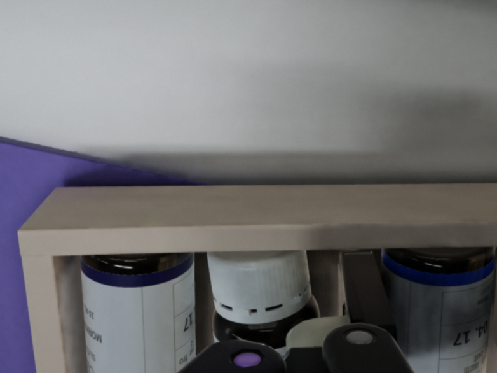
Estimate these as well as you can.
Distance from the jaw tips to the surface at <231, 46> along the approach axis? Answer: 0.011 meters more.
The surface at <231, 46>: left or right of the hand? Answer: Left, no doubt.
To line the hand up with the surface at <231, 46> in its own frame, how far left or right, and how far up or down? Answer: Shift 0.045 meters left and 0.054 meters up.
